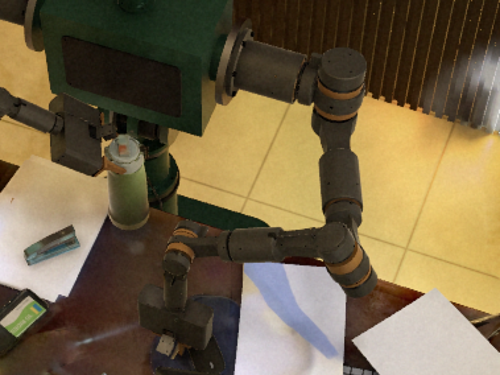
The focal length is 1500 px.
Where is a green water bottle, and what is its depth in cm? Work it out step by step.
Position in the image: (124, 186)
Edges: (108, 199), (147, 195)
Size in pixels = sqrt((147 - 108)^2 + (199 - 195)^2) = 39 px
Physical size ≈ 7.9 cm
Distance from the camera = focal length * physical size / size in pixels = 1500 * 7.9 / 39 = 303.8 cm
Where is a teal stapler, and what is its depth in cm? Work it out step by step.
Position in the image: (67, 238)
Edges: (26, 260), (74, 236)
Size in pixels = sqrt((74 - 26)^2 + (260 - 236)^2) = 54 px
Physical size ≈ 11.0 cm
Distance from the camera = focal length * physical size / size in pixels = 1500 * 11.0 / 54 = 305.6 cm
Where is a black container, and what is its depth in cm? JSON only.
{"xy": [3, 340], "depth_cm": 298.2}
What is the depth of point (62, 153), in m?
2.777
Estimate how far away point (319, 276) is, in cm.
303.5
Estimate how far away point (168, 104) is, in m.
2.838
